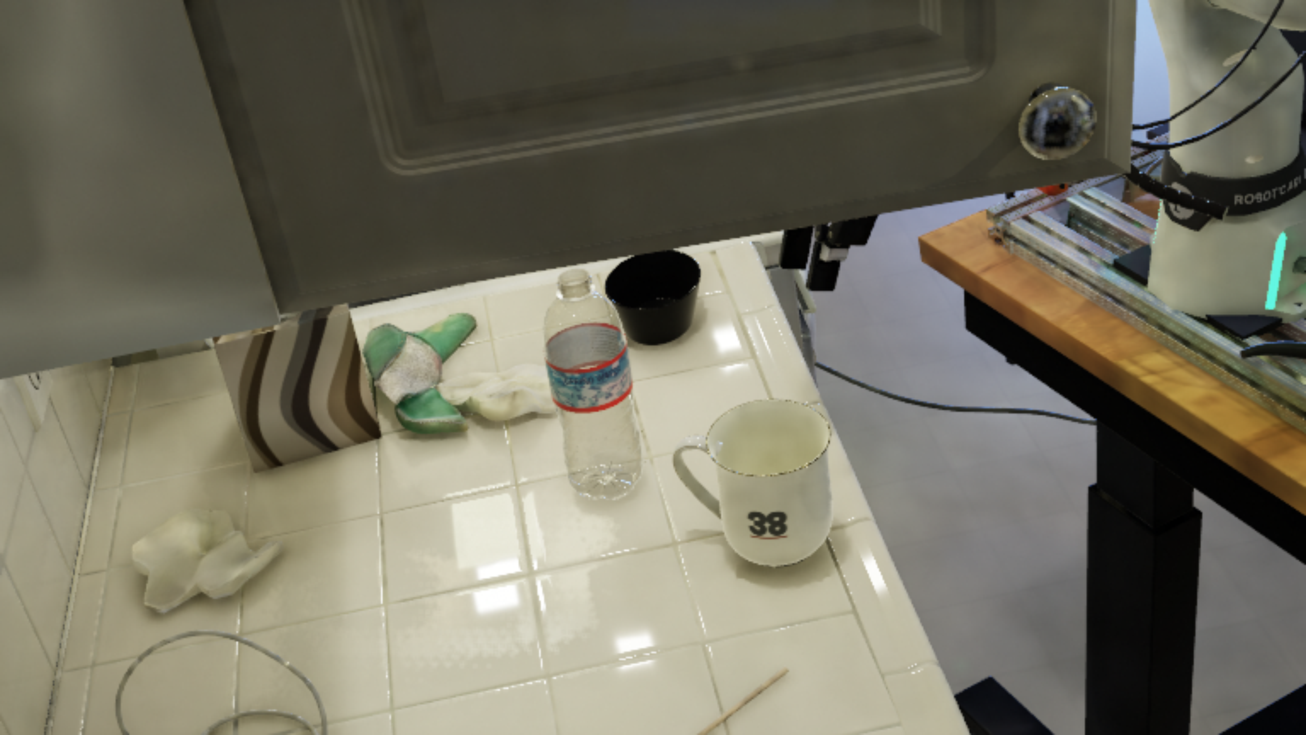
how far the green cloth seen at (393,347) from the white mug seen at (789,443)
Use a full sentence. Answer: Between the green cloth seen at (393,347) and the white mug seen at (789,443), the distance is 0.42 m.
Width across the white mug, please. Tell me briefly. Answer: Edge to edge, the white mug spans 0.10 m.
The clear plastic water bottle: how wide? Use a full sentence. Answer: Measured across, the clear plastic water bottle comes to 0.06 m.
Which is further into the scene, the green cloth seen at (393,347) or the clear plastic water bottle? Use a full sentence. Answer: Of the two, the green cloth seen at (393,347) and the clear plastic water bottle, the farther is the green cloth.
